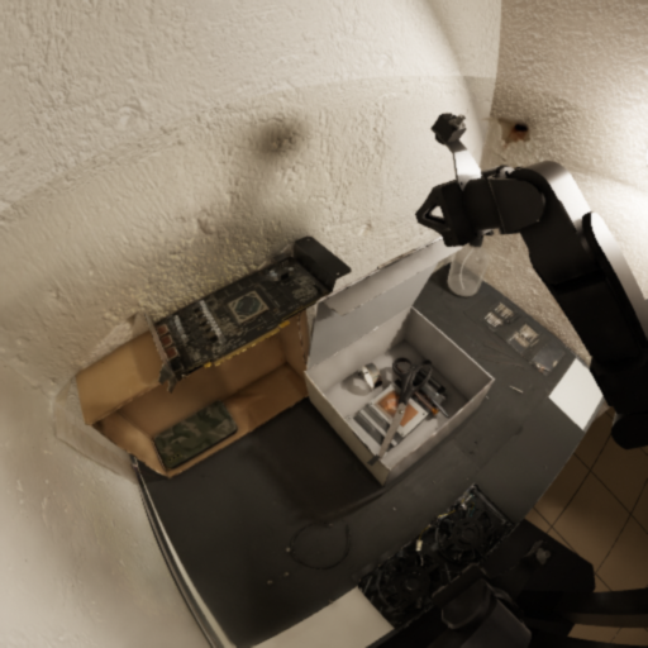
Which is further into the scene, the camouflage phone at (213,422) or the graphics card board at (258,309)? the camouflage phone
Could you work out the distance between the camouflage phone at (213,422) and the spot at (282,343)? 19.2 cm
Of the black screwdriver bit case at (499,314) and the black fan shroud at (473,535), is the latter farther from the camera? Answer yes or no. no
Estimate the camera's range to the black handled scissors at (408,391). 54.5 cm
